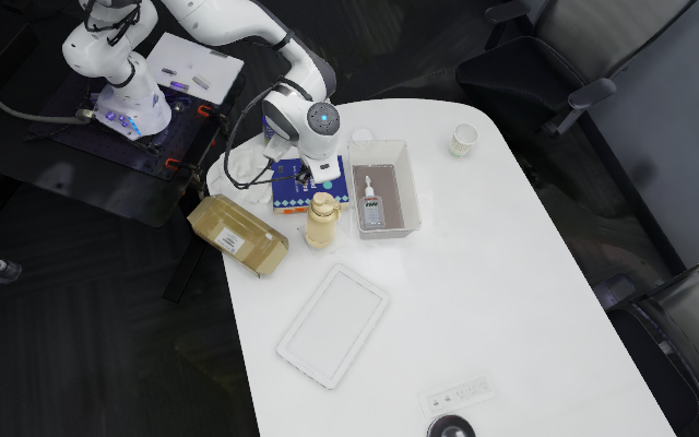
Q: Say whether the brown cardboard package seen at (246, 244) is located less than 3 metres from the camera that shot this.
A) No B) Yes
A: B
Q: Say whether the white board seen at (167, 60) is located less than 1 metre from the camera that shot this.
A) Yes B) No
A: B
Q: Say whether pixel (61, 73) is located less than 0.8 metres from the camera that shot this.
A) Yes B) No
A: B
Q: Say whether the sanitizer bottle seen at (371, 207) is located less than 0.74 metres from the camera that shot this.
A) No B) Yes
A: A
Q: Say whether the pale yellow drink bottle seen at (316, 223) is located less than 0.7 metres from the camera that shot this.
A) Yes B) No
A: B
